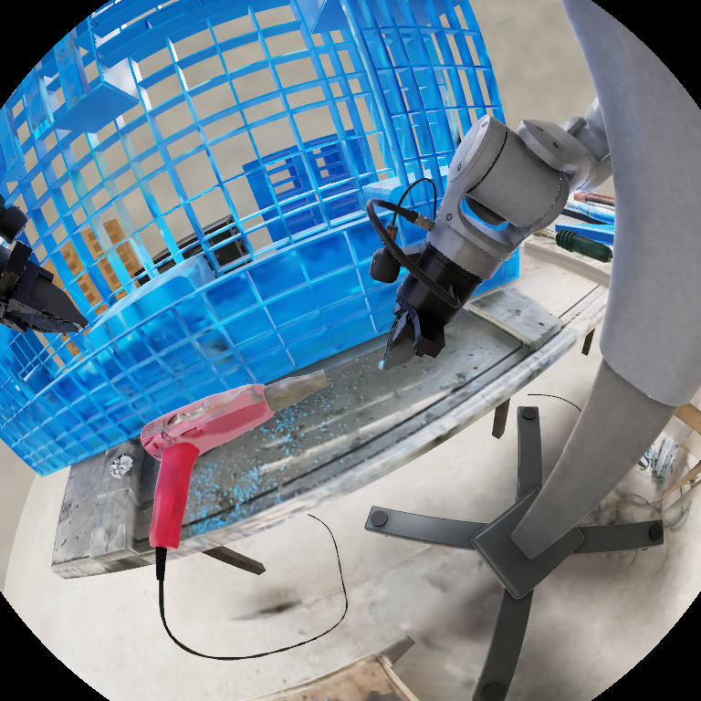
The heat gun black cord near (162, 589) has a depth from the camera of twenty centimetres.
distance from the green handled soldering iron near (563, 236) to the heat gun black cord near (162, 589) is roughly eighty-five centimetres
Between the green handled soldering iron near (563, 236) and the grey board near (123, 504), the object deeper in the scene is the green handled soldering iron.
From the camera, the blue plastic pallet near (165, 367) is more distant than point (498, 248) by fourteen centimetres.
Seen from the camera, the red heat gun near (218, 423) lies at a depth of thirty-four centimetres.
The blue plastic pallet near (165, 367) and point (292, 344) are nineteen centimetres apart.
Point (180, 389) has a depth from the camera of thirty-eight centimetres.
